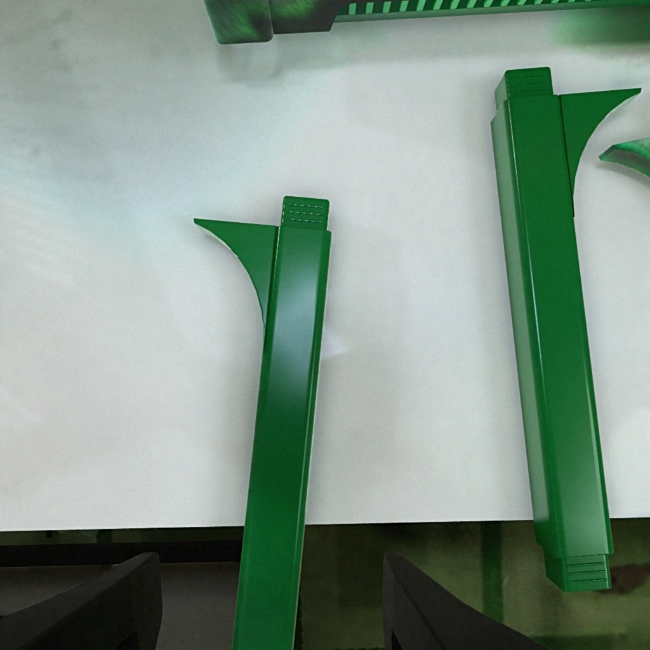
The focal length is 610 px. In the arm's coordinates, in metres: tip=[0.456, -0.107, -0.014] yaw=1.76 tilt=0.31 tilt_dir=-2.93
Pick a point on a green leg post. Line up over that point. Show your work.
Green leg post: at (282, 260)
Spot straight below the gripper: (294, 501)
Error right in the image ≈ -0.005 m
Error up in the image ≈ 0.077 m
Image right, in the arm's axes = (cos(yaw), sin(yaw)) = (cos(1.76), sin(1.76)) = (-0.188, 0.982)
Image up, in the arm's axes = (-sin(yaw), cos(yaw)) = (-0.982, -0.188)
Move = error right · image right + error up · image up = -0.005 · (-0.188, 0.982) + 0.077 · (-0.982, -0.188) = (-0.075, -0.019) m
New position = tip + move = (0.456, -0.107) + (-0.075, -0.019) = (0.381, -0.126) m
Distance to move = √((-0.075)² + (-0.019)²) = 0.077 m
Lined up before the move (within 0.02 m)? 0.077 ≥ 0.02, so no
